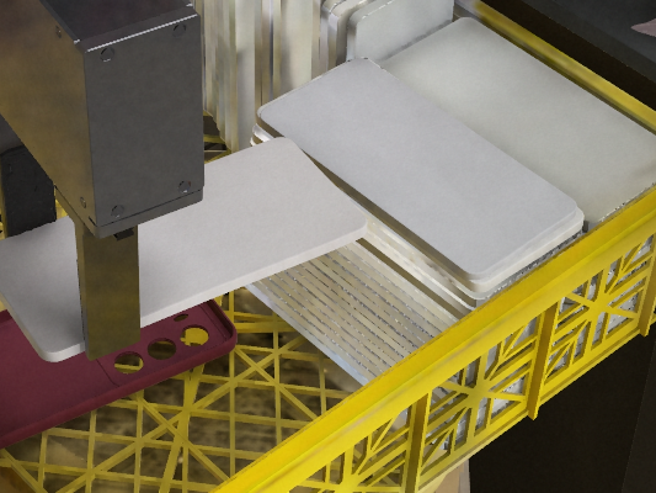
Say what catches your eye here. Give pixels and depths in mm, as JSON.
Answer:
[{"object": "thin rectangular slab", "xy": [355, 260], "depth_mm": 870}, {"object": "thin upright slab", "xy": [208, 81], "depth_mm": 1038}, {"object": "yellow plastic crate", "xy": [384, 401], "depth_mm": 765}, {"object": "white rectangular slab", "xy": [383, 118], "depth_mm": 879}]

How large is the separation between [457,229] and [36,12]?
0.273 metres

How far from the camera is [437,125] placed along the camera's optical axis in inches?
34.54

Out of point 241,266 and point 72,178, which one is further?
point 241,266

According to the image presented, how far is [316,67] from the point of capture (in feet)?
3.092

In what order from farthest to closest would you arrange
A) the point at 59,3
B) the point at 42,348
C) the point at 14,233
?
the point at 14,233 > the point at 42,348 > the point at 59,3

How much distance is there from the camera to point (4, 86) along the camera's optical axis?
67.7 cm

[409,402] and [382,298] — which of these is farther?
[382,298]

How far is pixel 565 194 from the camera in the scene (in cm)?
84.5

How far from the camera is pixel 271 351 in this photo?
0.928m

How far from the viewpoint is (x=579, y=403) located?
1099 millimetres

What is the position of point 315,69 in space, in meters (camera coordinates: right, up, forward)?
(-0.006, 0.092, 0.944)

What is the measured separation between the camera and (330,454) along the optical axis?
0.755 meters

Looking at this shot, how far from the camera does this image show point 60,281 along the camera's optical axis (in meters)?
0.765

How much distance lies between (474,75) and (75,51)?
36.6cm

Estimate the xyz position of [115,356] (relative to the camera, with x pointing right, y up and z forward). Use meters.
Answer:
(-0.108, -0.056, 0.920)

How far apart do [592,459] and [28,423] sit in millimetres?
387

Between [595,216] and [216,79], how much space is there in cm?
26.6
